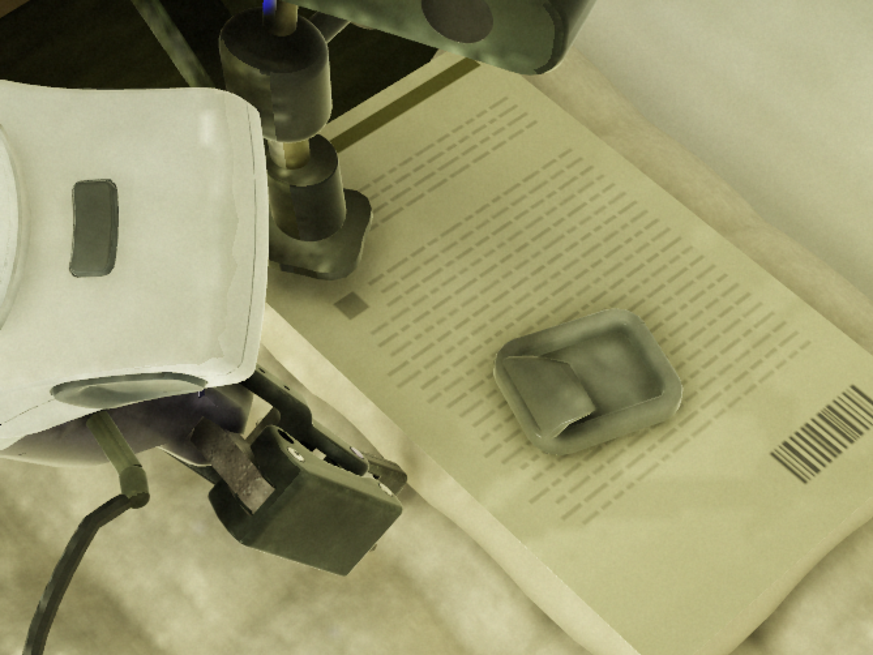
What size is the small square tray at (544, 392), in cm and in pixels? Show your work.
Physical size ≈ 5.3 cm
Opposite edges: (510, 407), (664, 354)
Size in pixels = √((664 - 510)² + (407 - 354)²) = 163 px
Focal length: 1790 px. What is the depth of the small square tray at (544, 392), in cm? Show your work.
Depth = focal length × physical size / size in pixels = 1790 × 5.3 / 163 = 58.2 cm
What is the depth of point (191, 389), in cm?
39.5
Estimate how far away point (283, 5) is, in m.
0.483
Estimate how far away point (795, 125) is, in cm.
63.5
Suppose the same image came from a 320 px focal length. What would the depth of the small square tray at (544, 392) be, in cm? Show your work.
Depth = focal length × physical size / size in pixels = 320 × 5.3 / 163 = 10.4 cm
